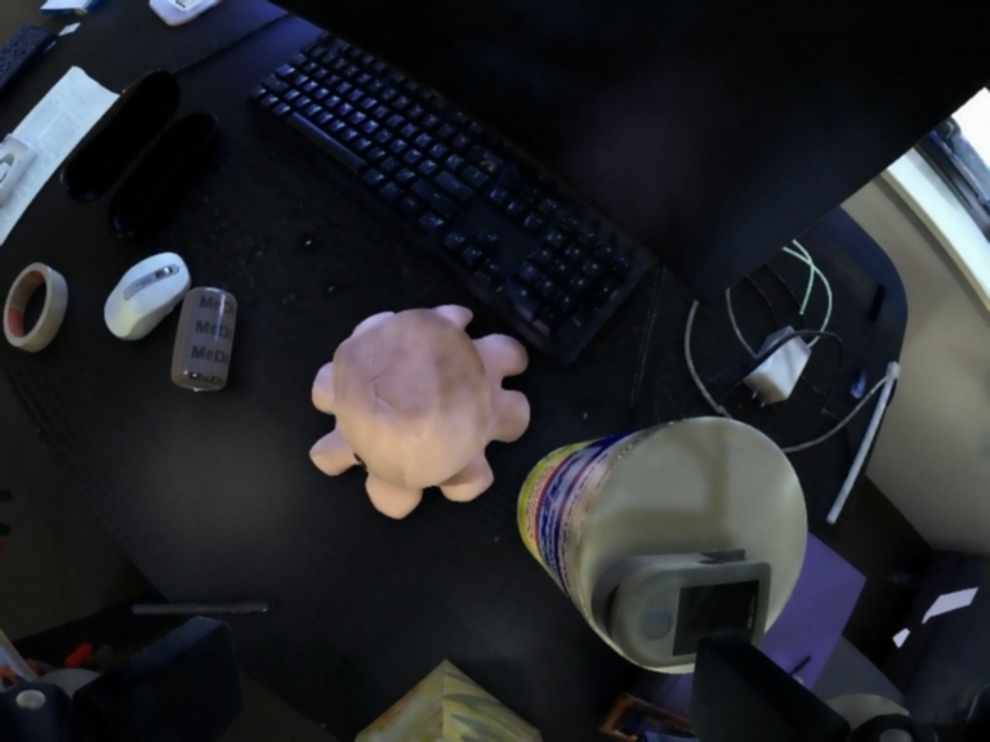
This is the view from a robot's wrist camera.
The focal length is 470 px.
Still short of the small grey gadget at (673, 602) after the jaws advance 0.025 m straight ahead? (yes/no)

yes

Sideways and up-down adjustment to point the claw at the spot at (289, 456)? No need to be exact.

0.16 m left / 0.02 m up

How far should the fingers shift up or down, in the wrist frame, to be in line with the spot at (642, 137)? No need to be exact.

0.21 m up

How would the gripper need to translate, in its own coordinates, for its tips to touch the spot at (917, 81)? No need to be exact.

0.18 m right / 0.18 m up / 0.01 m forward

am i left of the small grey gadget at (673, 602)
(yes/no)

yes

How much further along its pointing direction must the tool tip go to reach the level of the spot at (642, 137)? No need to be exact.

0.14 m

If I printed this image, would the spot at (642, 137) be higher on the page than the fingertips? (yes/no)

yes

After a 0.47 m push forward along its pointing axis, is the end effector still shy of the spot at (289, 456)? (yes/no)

no

